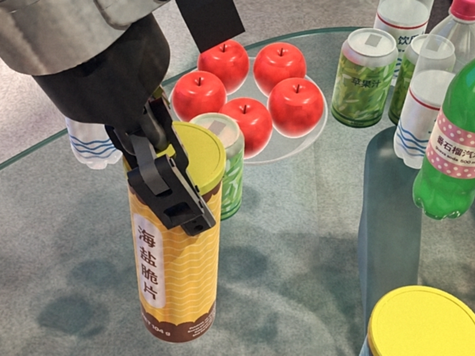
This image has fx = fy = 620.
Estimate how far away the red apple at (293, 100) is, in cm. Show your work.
Actual size ≈ 7.2 cm
Endpoints: (287, 79), (305, 134)
Size in pixels = √((305 − 287)² + (134 − 79)²) = 58 px
Distance = focal length × actual size ÷ size in pixels = 620 × 7.2 ÷ 58 = 77.0 cm
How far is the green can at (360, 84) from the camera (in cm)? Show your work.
Actual size ≈ 12.4 cm
Endpoints: (350, 127), (375, 28)
Size in pixels = √((375 − 350)² + (127 − 28)²) = 102 px
Distance = focal length × actual size ÷ size in pixels = 620 × 12.4 ÷ 102 = 75.4 cm
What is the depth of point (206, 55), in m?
0.801
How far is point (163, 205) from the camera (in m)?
0.358
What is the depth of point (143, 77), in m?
0.332
